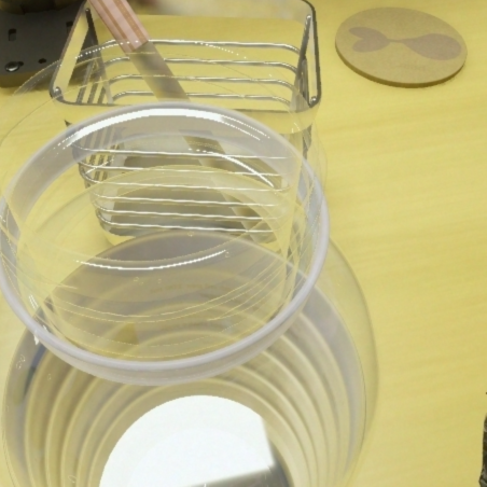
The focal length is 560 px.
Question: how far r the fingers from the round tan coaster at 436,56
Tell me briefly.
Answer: The gap is 35.5cm.

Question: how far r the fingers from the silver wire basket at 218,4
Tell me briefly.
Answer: The gap is 20.9cm.

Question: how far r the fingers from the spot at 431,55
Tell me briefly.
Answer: The gap is 35.5cm.

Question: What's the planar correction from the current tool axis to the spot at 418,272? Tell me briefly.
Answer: You'd move 10.3cm right and 7.8cm down.

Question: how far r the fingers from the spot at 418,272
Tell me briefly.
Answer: The gap is 21.2cm.

